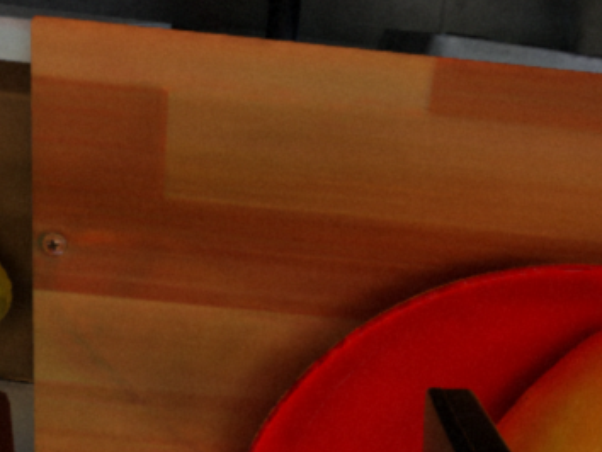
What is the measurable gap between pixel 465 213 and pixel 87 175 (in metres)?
0.10

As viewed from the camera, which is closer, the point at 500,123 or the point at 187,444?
the point at 500,123

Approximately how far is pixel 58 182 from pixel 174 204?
0.106ft

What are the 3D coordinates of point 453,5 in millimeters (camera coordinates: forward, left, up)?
(743, -148, 214)

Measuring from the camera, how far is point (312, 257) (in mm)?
212

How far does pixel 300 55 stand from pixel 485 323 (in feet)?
0.30

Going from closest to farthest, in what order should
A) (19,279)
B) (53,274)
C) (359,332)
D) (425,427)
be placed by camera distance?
(425,427)
(359,332)
(53,274)
(19,279)

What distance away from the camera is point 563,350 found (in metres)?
0.22

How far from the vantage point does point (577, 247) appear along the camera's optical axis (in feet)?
0.69

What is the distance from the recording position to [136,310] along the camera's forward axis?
0.22 m

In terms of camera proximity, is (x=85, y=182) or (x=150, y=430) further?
(x=150, y=430)

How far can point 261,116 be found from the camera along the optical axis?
0.20 metres

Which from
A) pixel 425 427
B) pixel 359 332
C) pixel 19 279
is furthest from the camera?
pixel 19 279

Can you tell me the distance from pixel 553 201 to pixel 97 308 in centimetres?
13.2

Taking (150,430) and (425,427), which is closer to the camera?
(425,427)

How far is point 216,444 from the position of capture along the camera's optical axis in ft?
0.75

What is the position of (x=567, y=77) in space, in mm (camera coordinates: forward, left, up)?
(199, -70, 39)

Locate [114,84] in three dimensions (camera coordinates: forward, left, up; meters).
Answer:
(0.199, 0.049, 0.037)

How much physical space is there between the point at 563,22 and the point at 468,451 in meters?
0.74

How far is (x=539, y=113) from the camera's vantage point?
0.20 metres

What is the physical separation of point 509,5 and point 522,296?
598mm

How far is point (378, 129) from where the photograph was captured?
0.665 ft

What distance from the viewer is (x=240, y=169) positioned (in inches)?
8.08
